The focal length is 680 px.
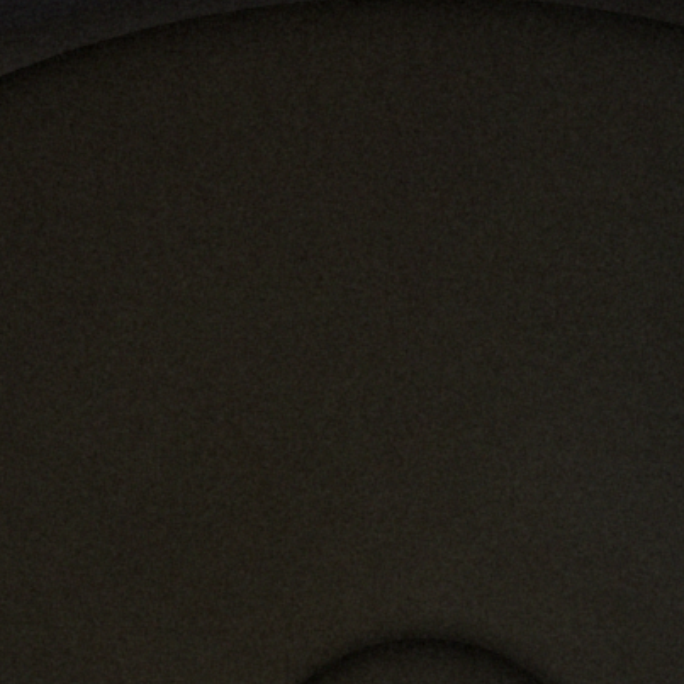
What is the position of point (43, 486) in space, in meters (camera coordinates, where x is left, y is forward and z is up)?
(0.029, 0.061, -0.014)

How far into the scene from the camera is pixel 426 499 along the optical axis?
0.307 ft

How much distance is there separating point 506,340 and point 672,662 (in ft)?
0.15

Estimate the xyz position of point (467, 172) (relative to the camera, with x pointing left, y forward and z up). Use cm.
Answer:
(-1.3, 6.7, 1.8)

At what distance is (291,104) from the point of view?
0.211 ft

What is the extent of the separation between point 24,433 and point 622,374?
0.201ft

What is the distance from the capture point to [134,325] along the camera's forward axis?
0.222ft

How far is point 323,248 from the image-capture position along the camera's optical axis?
0.07m

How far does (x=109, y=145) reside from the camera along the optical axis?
59mm

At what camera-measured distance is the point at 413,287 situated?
7.6cm

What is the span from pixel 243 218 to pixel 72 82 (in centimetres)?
2.3

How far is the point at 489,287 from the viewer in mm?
73

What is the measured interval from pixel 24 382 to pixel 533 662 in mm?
91

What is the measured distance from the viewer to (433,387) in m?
0.08

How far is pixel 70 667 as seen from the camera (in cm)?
6.0

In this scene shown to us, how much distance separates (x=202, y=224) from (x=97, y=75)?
0.02 meters

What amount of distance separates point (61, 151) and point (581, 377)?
5.9cm

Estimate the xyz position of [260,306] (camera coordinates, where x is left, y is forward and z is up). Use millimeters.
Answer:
(9, 75, 4)
